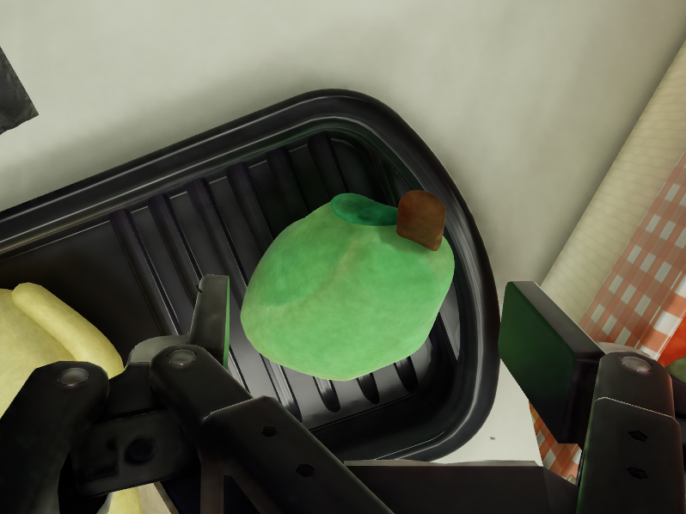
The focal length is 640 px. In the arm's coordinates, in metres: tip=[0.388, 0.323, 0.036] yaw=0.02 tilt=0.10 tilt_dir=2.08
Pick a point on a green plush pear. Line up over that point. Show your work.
Green plush pear: at (336, 286)
Where the gripper would land: (355, 279)
Offset right in the image ≈ -0.005 m
Offset up in the image ≈ -0.003 m
Image right, in the arm's axes = (cos(yaw), sin(yaw)) = (cos(0.02), sin(0.02)) = (1.000, 0.020)
Image up, in the arm's axes = (-sin(yaw), cos(yaw)) = (-0.020, 1.000)
Move = offset right × image right + offset up × image up = -0.005 × (1.000, 0.020) + (-0.003) × (-0.020, 1.000) = (-0.005, -0.003) m
Goal = tip + move = (0.388, 0.323) + (-0.005, -0.003) = (0.383, 0.320) m
Distance to move = √((-0.005)² + (-0.003)²) = 0.006 m
Lined up before the move (within 0.02 m)? 0.006 < 0.02, so yes
